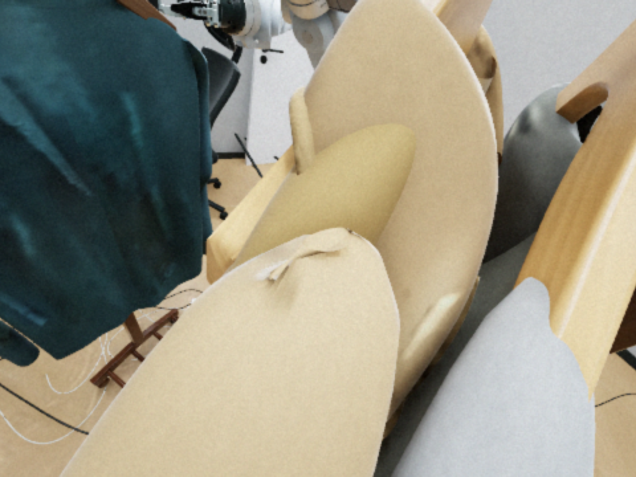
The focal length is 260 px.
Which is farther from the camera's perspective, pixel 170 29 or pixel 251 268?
pixel 170 29

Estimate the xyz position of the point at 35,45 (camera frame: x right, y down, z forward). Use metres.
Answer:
(-0.335, -0.226, 0.270)

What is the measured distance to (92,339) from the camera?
0.576 metres

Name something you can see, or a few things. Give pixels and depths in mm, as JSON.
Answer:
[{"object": "tan coat", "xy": [370, 184], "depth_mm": 63}, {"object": "brown hanger", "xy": [143, 12], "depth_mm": 324}]

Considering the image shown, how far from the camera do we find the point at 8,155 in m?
0.287

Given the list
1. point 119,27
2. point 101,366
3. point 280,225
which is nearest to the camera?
point 280,225

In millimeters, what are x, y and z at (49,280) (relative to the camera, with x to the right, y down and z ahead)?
(-483, 74, 413)

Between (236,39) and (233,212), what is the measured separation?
65.2cm

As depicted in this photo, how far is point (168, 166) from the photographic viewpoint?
0.472m

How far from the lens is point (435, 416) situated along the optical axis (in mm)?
68

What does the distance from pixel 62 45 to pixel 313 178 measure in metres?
0.445

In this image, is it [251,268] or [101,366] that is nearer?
[251,268]

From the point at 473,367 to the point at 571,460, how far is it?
21mm

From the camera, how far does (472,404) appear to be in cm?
6.3

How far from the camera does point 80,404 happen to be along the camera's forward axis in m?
0.906

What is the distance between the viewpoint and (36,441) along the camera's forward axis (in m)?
0.805

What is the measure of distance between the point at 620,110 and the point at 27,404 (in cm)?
156.5

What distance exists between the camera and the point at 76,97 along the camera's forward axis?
31.8 cm
